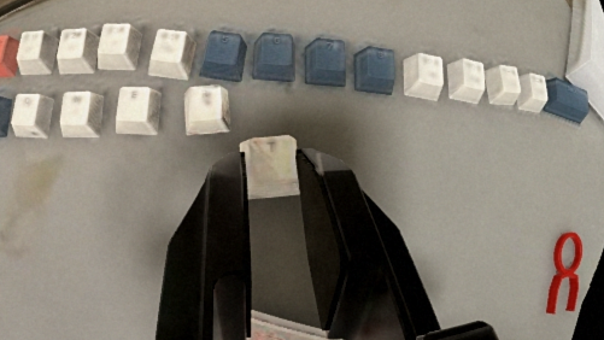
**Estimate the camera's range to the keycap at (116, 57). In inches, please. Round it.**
Approx. 6 in.

